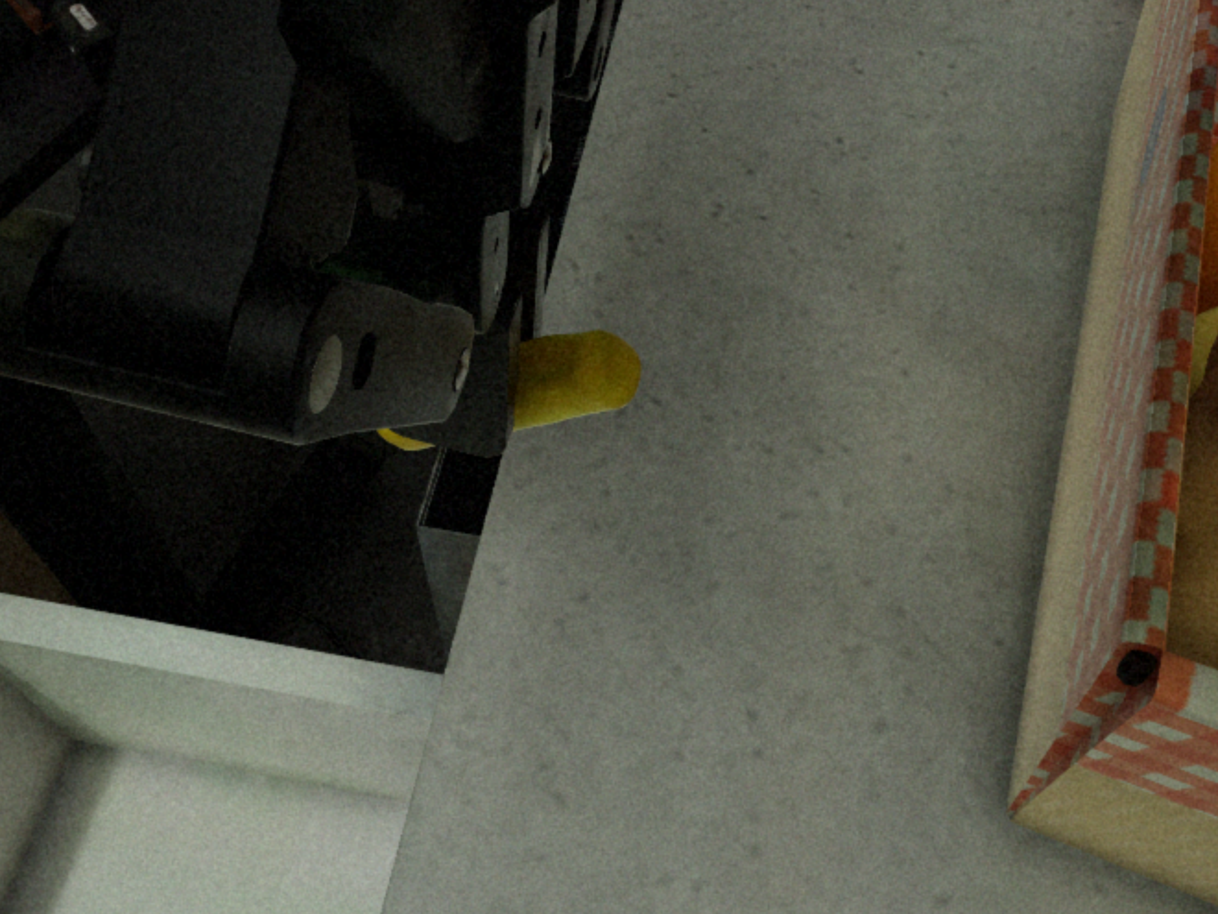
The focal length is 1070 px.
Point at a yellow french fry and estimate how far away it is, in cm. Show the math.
Location: (558, 386)
Edge pixels: (563, 334), (580, 415)
Size in pixels = √((580 − 563)² + (415 − 334)²) = 83 px
Real size ≈ 1.3 cm
Depth = focal length × real size ÷ size in pixels = 1070 × 1.3 ÷ 83 = 16.8 cm
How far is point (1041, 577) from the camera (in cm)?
23.2
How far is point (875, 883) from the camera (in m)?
0.197
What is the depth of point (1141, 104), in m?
0.239
